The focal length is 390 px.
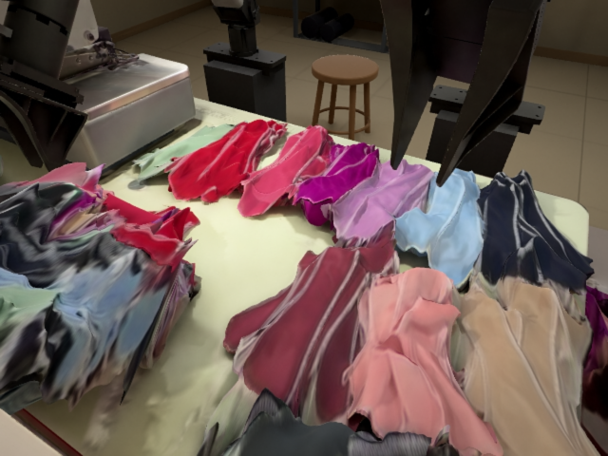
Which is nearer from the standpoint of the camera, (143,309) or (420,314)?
(143,309)

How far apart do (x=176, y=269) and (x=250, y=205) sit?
19.6 centimetres

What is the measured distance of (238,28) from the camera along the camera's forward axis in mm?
869

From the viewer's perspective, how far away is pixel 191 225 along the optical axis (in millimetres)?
490

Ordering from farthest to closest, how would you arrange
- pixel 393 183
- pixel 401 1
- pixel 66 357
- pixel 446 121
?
1. pixel 446 121
2. pixel 393 183
3. pixel 66 357
4. pixel 401 1

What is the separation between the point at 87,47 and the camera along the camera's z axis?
0.558m

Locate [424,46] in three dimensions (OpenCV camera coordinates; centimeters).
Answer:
(7.7, -11.6, 25.0)

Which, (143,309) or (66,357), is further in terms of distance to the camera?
(143,309)

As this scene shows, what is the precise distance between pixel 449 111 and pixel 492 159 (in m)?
0.120

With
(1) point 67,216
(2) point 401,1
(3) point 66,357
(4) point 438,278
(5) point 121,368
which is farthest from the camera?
(4) point 438,278

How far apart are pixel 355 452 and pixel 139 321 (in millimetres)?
184

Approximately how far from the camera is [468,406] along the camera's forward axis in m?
0.294

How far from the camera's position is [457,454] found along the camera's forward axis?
26.6 centimetres

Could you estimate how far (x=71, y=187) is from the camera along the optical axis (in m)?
0.358

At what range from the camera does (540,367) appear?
0.327 meters

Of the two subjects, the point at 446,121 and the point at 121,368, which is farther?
the point at 446,121

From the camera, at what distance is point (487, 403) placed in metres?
0.306

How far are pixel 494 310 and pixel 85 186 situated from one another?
41.7cm

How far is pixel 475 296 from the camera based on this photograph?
1.287 ft

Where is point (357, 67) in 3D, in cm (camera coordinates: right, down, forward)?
(25.9, -77.1, 188.0)

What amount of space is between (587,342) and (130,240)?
0.416m

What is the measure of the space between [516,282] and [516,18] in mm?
281

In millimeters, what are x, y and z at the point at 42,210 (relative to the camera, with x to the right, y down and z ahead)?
(-224, -15, 334)
